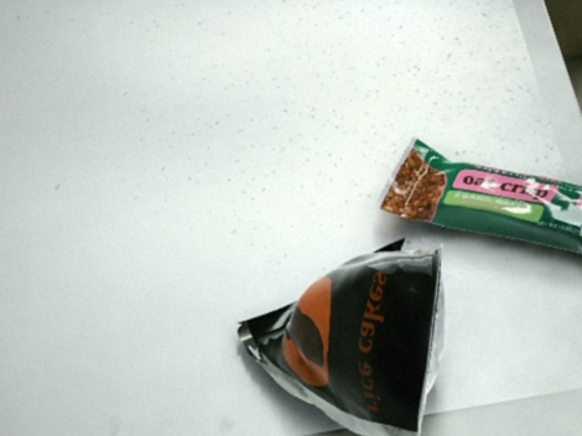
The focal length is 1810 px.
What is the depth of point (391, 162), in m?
1.069
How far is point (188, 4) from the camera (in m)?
1.198
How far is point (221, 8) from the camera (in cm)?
119.2
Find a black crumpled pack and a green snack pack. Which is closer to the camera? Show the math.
Black crumpled pack: at (378, 328), depth: about 88.7 cm
Green snack pack: at (443, 203), depth: about 100.9 cm
Depths: 88.7 < 100.9
Closer: black crumpled pack
